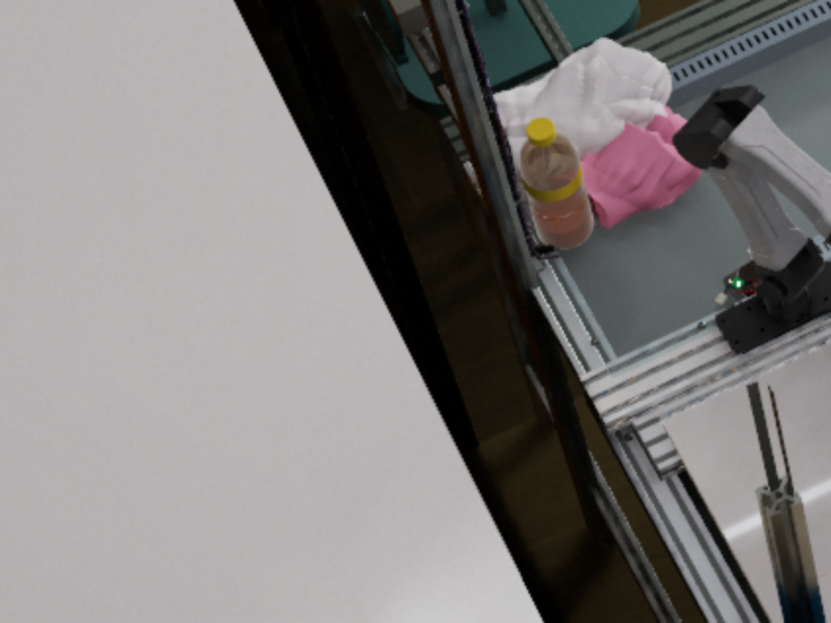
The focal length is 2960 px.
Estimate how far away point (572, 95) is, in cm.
427.0
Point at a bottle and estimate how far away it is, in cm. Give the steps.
Location: (562, 226)
Edges: (524, 190), (583, 175)
Size in pixels = √((583 - 524)² + (190 - 175)²) = 61 px
Physical size ≈ 8.5 cm
Depth = focal length × physical size / size in pixels = 2960 × 8.5 / 61 = 412.5 cm
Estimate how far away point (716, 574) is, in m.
3.974
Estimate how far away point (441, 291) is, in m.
5.213
